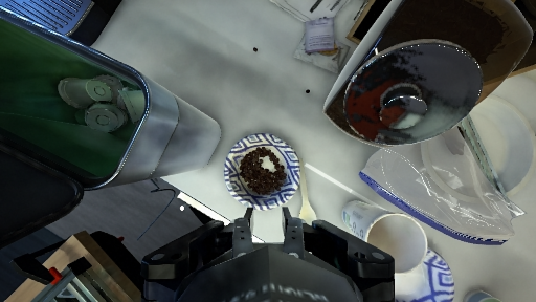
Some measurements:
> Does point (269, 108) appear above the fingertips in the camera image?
Yes
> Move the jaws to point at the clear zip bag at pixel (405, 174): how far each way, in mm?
254 mm right, then 31 mm up
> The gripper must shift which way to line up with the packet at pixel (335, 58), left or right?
Right
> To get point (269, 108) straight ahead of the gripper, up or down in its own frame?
Up
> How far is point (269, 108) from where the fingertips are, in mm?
Approximately 244 mm
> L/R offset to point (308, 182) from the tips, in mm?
87 mm right
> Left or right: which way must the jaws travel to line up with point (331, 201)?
Right
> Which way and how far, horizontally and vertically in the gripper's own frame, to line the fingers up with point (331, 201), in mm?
136 mm right, then 34 mm down
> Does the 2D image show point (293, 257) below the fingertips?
Yes
